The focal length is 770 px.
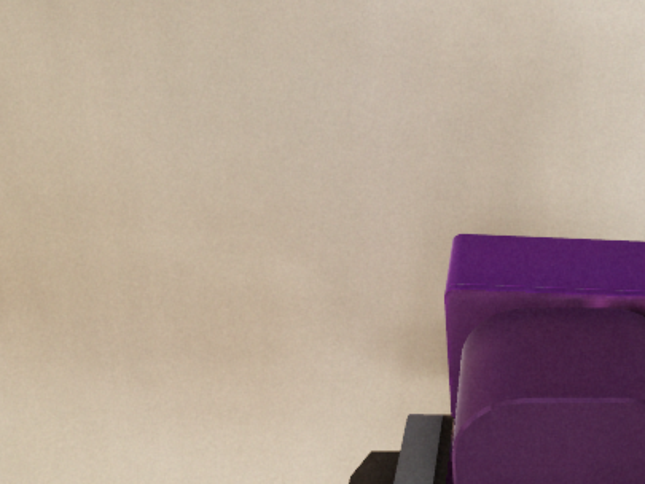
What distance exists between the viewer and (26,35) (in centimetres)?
15.3

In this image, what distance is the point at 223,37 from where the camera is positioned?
0.144 m

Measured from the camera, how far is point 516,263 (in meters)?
0.101

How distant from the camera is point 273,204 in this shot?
6.19 inches

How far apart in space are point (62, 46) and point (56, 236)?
0.127 ft

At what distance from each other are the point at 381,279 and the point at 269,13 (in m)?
0.054

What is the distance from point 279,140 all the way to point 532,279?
0.068m

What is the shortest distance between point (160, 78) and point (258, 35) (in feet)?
0.066

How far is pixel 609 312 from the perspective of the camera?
9.1cm

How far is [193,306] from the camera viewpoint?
173 mm

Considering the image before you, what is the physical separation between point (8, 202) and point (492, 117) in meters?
0.096

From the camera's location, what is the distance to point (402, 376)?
170 mm

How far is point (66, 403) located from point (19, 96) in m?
0.072

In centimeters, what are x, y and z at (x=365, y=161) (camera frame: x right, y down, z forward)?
(0.9, -1.5, 14.8)

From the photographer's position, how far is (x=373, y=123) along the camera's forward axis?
14.5 centimetres

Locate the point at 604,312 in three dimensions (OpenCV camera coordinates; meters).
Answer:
(0.035, 0.009, 0.091)

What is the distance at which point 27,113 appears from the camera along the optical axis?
0.524 ft

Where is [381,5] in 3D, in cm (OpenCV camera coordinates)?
(1.1, -3.9, 13.5)
